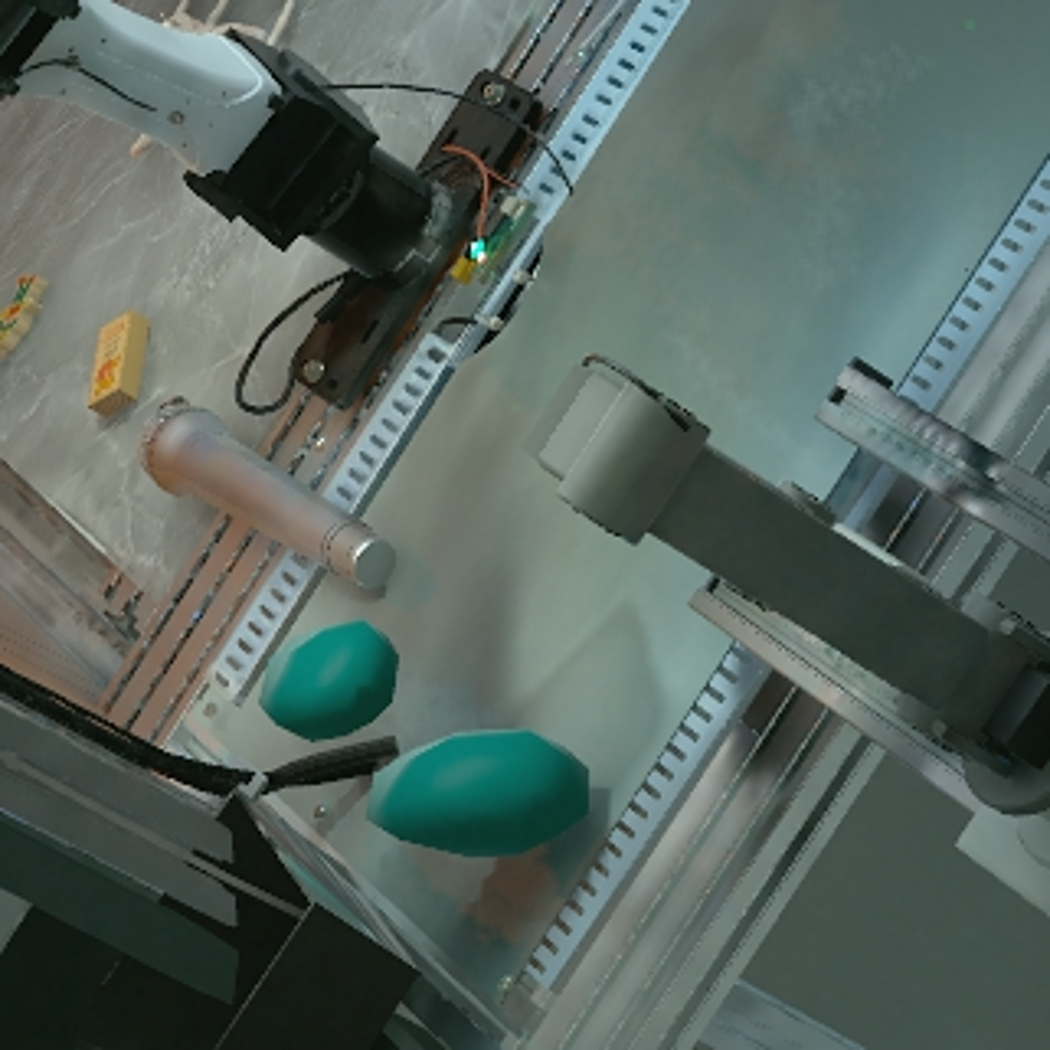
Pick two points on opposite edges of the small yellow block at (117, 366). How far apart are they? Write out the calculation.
Real span ~ 6.2 cm
Edge pixels: (110, 415), (126, 314)
Apparent span = sqrt((126 - 110)**2 + (415 - 314)**2) = 102 px
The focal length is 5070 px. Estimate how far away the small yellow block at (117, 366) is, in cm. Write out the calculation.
Distance = focal length * real span / apparent span = 5070 * 6.2 / 102 = 308.2 cm
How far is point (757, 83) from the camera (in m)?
2.61
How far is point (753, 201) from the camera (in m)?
2.56
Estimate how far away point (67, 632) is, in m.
2.99
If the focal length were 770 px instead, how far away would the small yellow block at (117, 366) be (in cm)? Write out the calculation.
Distance = focal length * real span / apparent span = 770 * 6.2 / 102 = 46.8 cm
